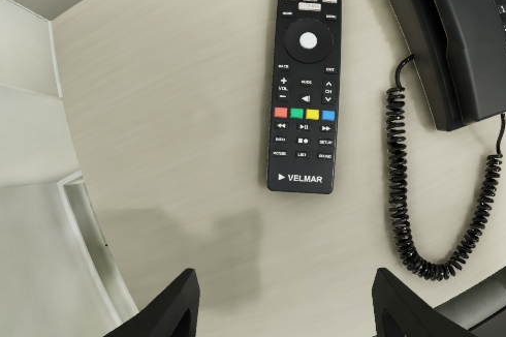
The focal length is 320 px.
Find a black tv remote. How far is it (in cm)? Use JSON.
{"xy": [313, 129], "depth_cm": 21.0}
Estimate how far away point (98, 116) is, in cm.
23.2
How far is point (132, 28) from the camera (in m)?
0.232
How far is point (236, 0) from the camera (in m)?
0.230
